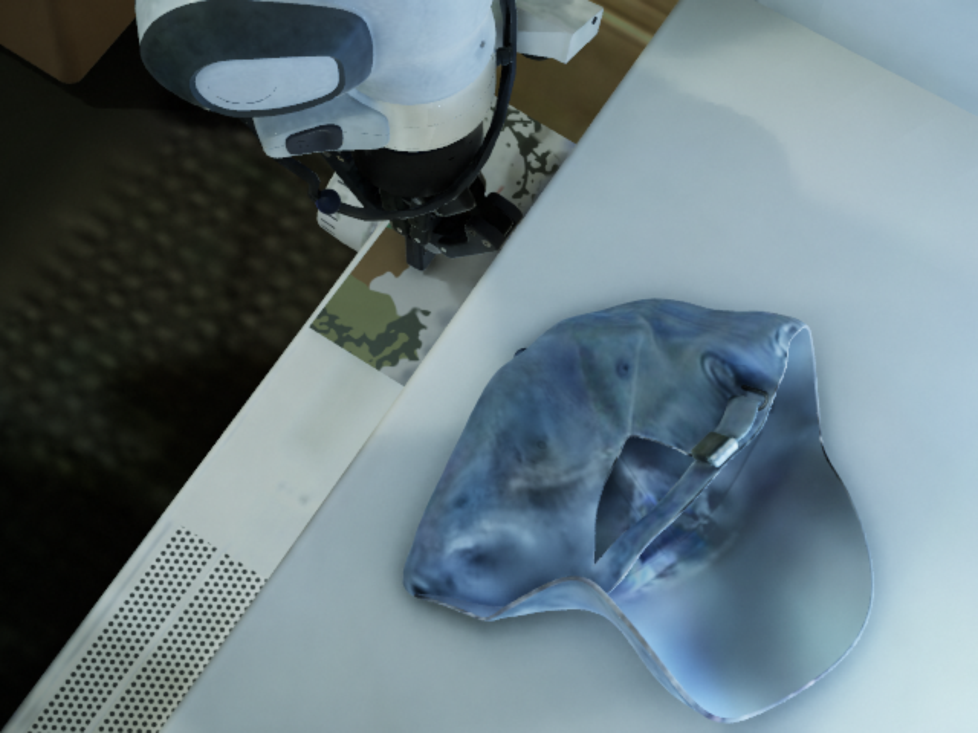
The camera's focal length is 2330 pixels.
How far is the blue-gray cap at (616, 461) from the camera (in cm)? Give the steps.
True span ≈ 21.1 cm
Opposite edges: (475, 403), (872, 568)
Span in pixels = √((872 − 475)² + (568 − 403)²) = 430 px
Distance from the camera = focal length × true span / span in pixels = 2330 × 21.1 / 430 = 114.3 cm
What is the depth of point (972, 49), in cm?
123.5
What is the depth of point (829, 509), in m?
1.16
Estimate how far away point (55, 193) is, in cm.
211.4
